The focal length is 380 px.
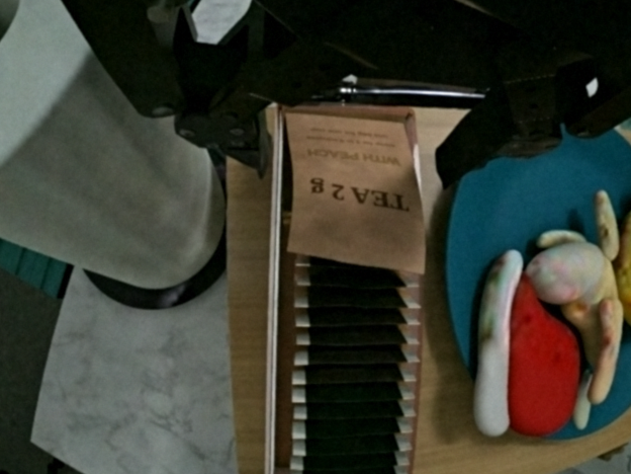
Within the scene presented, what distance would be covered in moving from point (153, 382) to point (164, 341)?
4.6 cm

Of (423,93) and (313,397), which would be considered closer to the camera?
(313,397)

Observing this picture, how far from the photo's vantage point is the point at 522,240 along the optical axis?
0.251 metres

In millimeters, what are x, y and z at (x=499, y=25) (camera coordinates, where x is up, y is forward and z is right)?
(38, 57, 34)

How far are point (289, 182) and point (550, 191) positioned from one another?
0.206 m

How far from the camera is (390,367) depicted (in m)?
0.181

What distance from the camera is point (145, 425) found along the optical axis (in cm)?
34.0

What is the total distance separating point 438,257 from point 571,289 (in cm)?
9.6

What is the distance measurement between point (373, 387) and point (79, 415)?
34.9 centimetres

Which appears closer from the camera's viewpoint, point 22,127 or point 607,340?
point 22,127

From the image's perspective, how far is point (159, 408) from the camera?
1.129 ft

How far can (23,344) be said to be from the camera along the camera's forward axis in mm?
1115

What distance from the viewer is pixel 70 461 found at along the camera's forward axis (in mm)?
323

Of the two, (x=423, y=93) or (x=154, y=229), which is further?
(x=423, y=93)

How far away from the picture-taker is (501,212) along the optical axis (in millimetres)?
253

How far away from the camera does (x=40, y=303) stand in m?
1.147

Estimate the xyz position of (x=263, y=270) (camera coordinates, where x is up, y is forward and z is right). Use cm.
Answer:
(-2.1, 23.9, -3.3)
